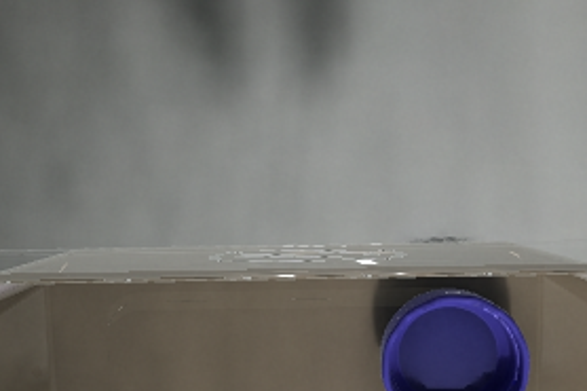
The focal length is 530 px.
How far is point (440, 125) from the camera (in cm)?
14.9
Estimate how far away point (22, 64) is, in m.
0.15
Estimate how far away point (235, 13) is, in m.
0.15
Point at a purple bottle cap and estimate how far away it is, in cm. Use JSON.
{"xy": [463, 370], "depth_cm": 15.1}
